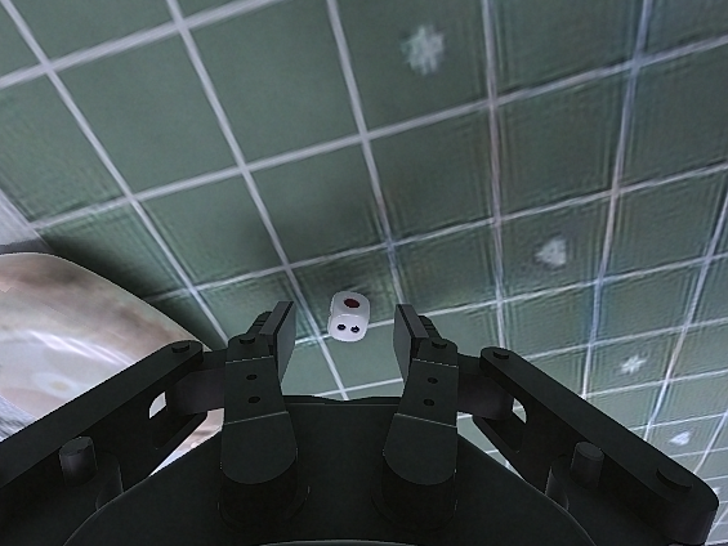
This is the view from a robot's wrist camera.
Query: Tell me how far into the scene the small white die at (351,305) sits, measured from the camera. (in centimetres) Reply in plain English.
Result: Approximately 16.2 centimeters.
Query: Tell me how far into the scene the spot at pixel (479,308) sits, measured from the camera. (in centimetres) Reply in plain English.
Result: Approximately 17.8 centimeters.
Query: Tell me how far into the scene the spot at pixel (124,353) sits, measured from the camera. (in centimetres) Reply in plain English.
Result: Approximately 13.7 centimeters.
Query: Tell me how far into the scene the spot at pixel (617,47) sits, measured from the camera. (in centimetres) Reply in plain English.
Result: Approximately 11.5 centimeters.
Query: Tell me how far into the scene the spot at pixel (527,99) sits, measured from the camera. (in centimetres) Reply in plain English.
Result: Approximately 12.3 centimeters.
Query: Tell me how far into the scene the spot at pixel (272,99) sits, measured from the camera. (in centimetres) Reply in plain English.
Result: Approximately 11.9 centimeters.
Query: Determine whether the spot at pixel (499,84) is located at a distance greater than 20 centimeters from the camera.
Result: no
